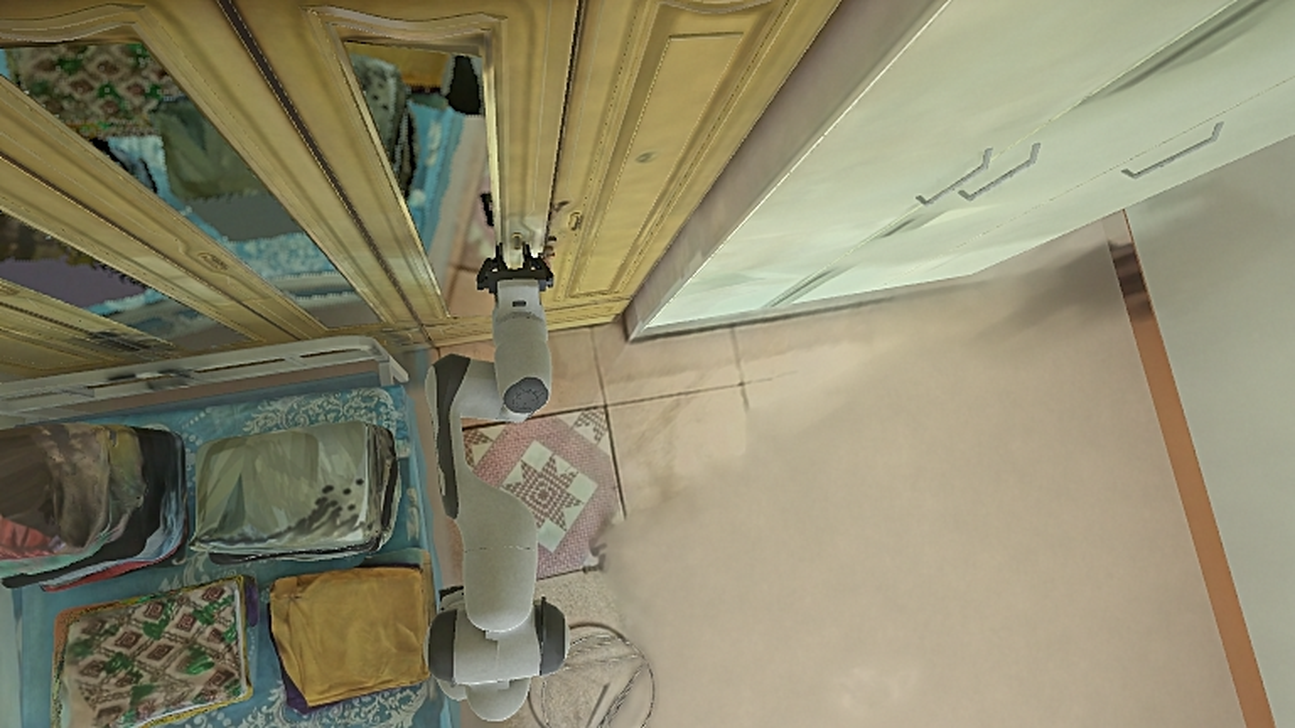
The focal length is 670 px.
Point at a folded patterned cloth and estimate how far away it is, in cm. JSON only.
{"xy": [107, 649], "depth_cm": 139.2}
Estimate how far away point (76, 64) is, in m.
0.605
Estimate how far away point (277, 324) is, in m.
1.552
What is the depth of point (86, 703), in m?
1.341
